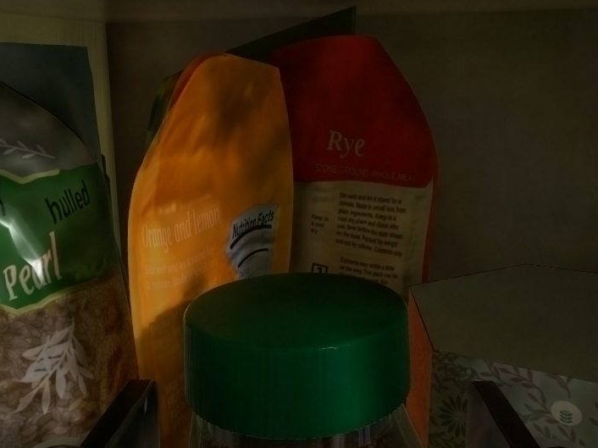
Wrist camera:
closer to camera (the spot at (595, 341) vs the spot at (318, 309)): spot at (318, 309)
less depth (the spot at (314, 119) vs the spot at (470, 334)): spot at (470, 334)
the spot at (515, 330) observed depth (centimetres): 23.4
